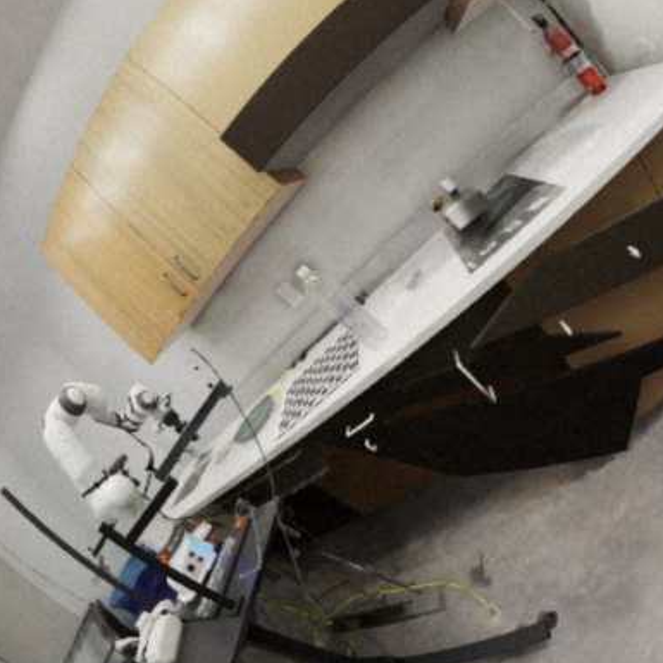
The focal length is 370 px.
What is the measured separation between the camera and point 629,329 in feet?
2.43

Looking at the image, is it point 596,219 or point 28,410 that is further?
point 28,410

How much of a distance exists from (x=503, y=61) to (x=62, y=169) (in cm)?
207.3

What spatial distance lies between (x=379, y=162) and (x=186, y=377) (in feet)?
4.70

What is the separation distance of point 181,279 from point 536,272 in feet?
3.56

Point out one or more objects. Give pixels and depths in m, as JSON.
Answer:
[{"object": "wall cupboard", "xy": [285, 179], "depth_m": 1.067}, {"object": "dark flat panel", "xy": [520, 197], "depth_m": 0.854}, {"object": "cabinet door", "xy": [192, 176], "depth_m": 1.018}, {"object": "checkerboard calibration board", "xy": [346, 355], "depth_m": 1.092}]

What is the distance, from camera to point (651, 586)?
1.748 feet

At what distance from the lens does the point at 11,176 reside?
146.2 centimetres

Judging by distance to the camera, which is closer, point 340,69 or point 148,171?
point 340,69

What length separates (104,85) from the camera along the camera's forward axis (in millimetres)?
1192

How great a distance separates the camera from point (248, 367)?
5.745 feet

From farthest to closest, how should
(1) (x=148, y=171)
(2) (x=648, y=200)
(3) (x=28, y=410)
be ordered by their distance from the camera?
(3) (x=28, y=410), (1) (x=148, y=171), (2) (x=648, y=200)

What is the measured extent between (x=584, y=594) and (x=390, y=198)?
150.3cm

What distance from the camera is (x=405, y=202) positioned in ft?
4.21

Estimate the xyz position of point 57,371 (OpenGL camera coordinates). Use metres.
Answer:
(-1.866, -0.277, -1.999)

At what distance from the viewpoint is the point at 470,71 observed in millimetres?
1009

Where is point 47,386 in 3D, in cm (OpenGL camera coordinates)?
(-194.4, -38.4, -195.7)

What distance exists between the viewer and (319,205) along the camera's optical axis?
134.3cm
